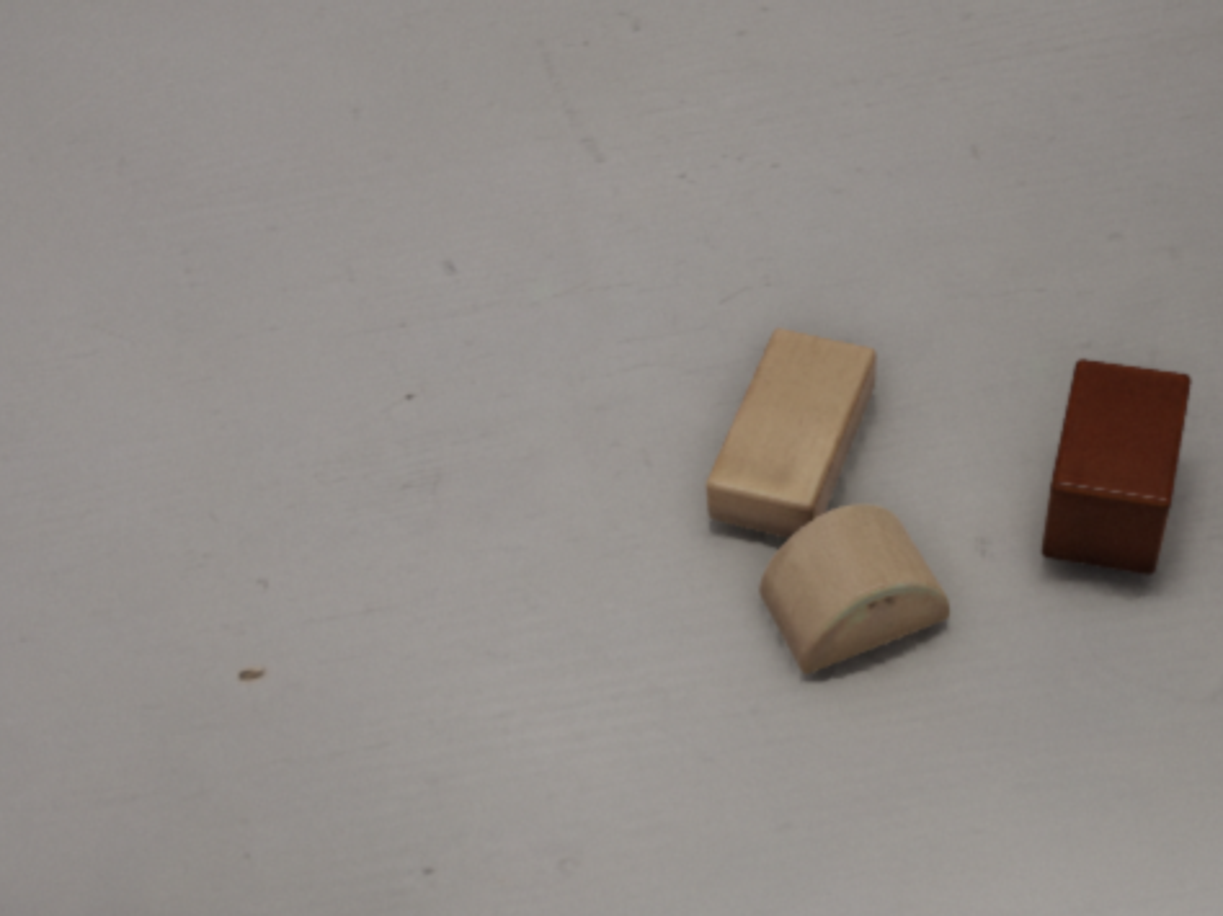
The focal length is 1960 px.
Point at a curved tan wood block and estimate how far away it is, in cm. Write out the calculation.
Pixel: (842, 587)
Edge pixels: (774, 622), (918, 550)
Size in pixels = sqrt((918 - 774)^2 + (622 - 550)^2) = 161 px
True size: about 4.2 cm
Distance = focal length * true size / size in pixels = 1960 * 4.2 / 161 = 51.1 cm
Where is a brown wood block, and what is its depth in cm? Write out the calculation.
Pixel: (1113, 411)
Edge pixels: (1098, 567), (1132, 366)
Size in pixels = sqrt((1132 - 1098)^2 + (567 - 366)^2) = 204 px
True size: about 5.4 cm
Distance = focal length * true size / size in pixels = 1960 * 5.4 / 204 = 51.9 cm
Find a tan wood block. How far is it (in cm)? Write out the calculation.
Pixel: (777, 408)
Edge pixels: (738, 412), (846, 455)
Size in pixels = sqrt((846 - 738)^2 + (455 - 412)^2) = 116 px
True size: about 3.2 cm
Distance = focal length * true size / size in pixels = 1960 * 3.2 / 116 = 54.1 cm
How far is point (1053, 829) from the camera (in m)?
0.484
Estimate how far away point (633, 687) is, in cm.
52.0
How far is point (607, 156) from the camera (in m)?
0.637
